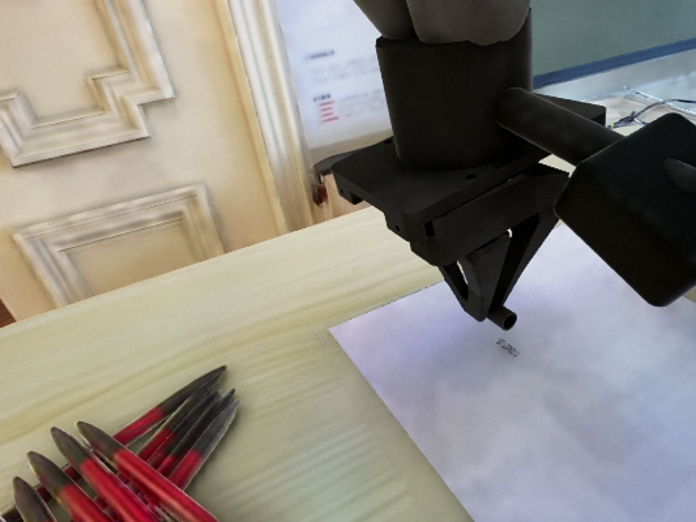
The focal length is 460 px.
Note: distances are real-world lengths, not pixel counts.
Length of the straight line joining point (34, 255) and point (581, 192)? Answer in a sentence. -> They're about 0.961 metres apart.
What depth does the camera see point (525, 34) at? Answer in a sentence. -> It's about 0.155 metres away.
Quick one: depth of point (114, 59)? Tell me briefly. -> 0.752 metres.
